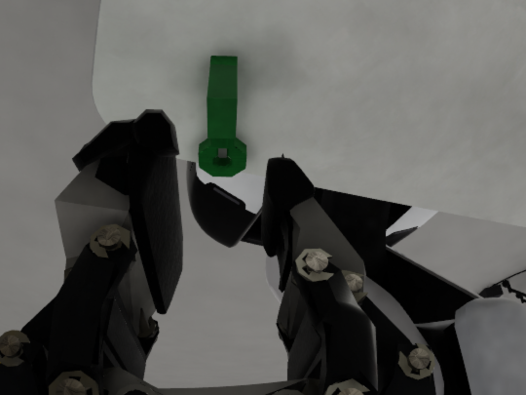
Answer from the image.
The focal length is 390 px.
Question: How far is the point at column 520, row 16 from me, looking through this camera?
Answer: 147 mm

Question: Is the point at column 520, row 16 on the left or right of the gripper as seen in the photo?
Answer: right

